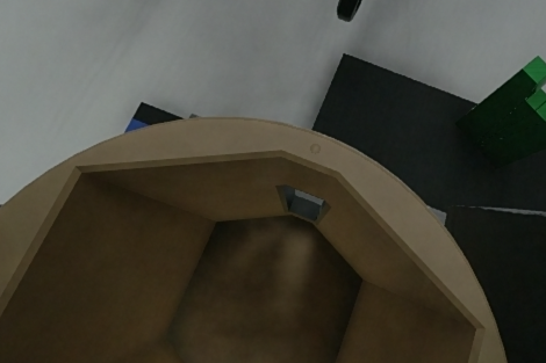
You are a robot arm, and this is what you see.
fingertips to the point at [435, 179]: 0.080 metres
